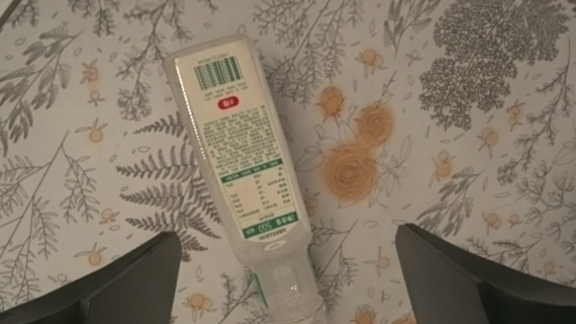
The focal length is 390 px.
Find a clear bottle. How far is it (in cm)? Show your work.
Position in the image: (251, 205)
Opposite edges: (214, 205), (296, 178)
Span in pixels = sqrt((296 - 214)^2 + (205 - 178)^2) = 86 px
Physical span: about 5.4 cm
Depth = focal length * physical span / span in pixels = 390 * 5.4 / 86 = 24.5 cm
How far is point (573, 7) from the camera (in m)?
0.321
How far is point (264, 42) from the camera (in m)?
0.290
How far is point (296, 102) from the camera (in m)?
0.298
